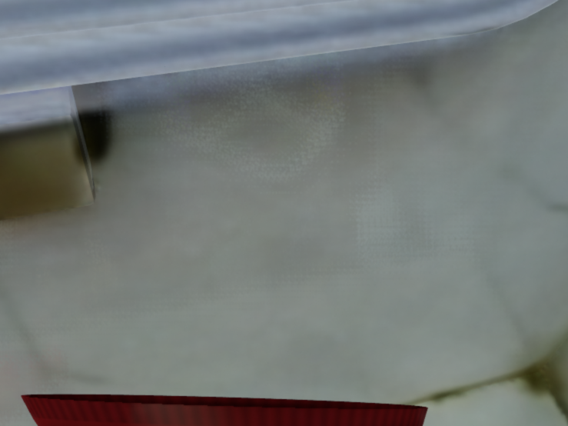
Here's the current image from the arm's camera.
pixel (402, 32) camera distance (centimetres) ... 14.9
lens-to-pixel (324, 58) distance (centimetres) ... 17.1
d(pixel (475, 38), pixel (7, 229)) (centimetres) ... 14.0
